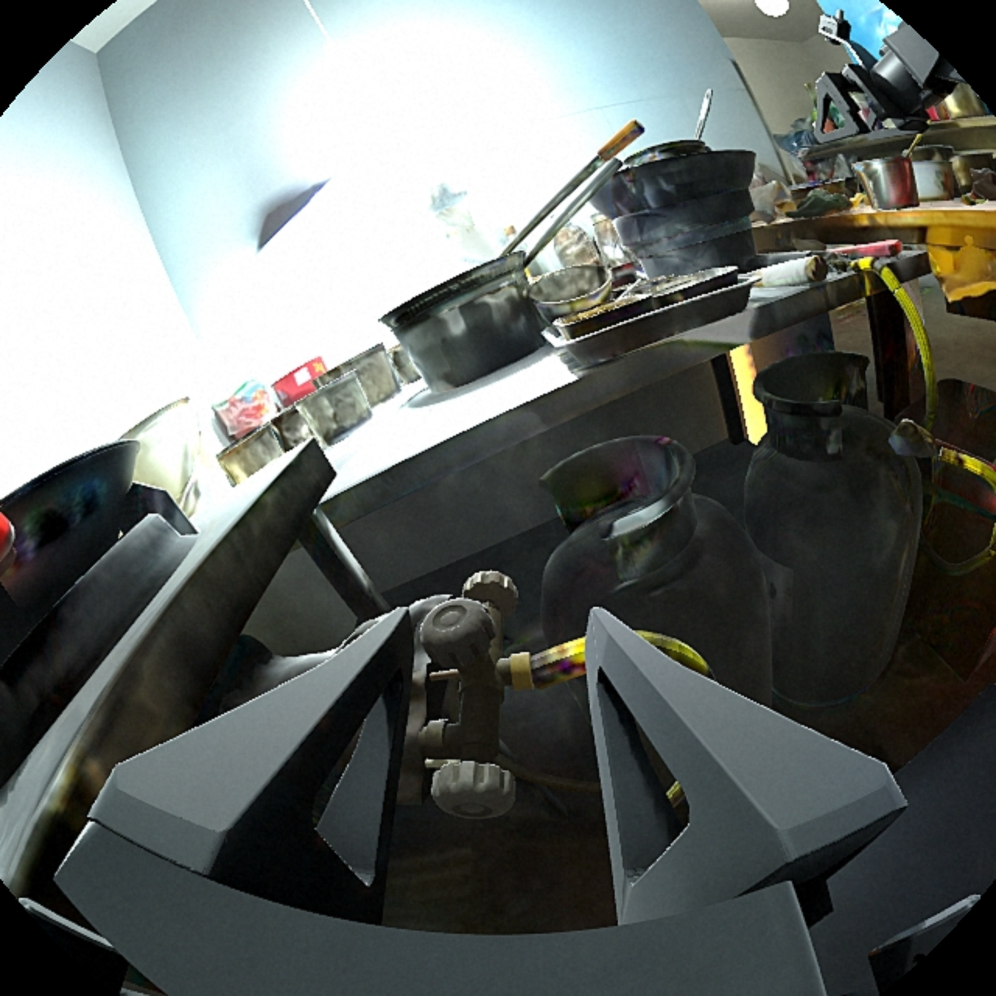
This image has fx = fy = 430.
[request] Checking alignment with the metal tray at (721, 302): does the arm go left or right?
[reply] I'd say right.
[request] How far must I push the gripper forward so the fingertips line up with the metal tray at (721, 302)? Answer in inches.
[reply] Looks like 13.5 in.
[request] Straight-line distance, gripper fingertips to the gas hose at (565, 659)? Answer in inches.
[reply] It measures 3.1 in.
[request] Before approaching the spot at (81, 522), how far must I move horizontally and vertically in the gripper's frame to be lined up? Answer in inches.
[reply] The alignment correction needed for the spot at (81, 522) in gripper coordinates is 9.9 in to the left and 0.5 in down.
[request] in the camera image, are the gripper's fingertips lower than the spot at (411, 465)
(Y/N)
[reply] Y.
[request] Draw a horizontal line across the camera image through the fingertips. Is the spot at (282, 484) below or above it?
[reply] In the camera image, the spot at (282, 484) is above the fingertips.
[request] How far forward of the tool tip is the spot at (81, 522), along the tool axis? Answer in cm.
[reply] 7.3 cm more.
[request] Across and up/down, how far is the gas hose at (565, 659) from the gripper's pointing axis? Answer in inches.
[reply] Aligning the claw with the gas hose at (565, 659) in the tool frame takes 1.1 in to the right and 2.3 in down.
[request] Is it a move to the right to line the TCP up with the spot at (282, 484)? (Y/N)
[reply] N
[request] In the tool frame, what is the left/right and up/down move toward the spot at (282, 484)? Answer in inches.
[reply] The alignment correction needed for the spot at (282, 484) in the gripper's frame is 6.5 in to the left and 1.8 in down.
